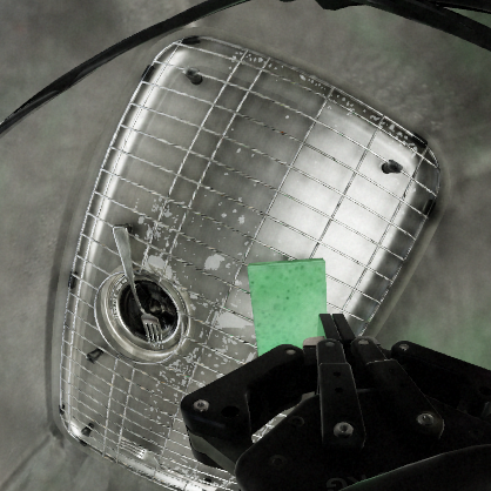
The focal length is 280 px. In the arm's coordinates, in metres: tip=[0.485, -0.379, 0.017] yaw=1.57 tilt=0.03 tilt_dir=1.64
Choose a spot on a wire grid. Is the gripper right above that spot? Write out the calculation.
Wire grid: at (195, 74)
Spot straight below the gripper: (308, 280)
Gap right in the picture: about -0.119 m
Gap up in the picture: about 0.214 m
Picture right, in the arm's axes = (cos(yaw), sin(yaw)) = (cos(1.57), sin(1.57)) = (0.001, 1.000)
Picture up, in the arm's axes = (-sin(yaw), cos(yaw)) = (-1.000, 0.001)
Move = gap right * picture right + gap up * picture up = -0.119 * (0.001, 1.000) + 0.214 * (-1.000, 0.001) = (-0.214, -0.119) m
Goal = tip + move = (0.485, -0.379) + (-0.214, -0.119) = (0.271, -0.498) m
Length of the move = sqrt((-0.214)^2 + (-0.119)^2) = 0.245 m
Lined up (within 0.02 m)? 0.245 >= 0.02, so no
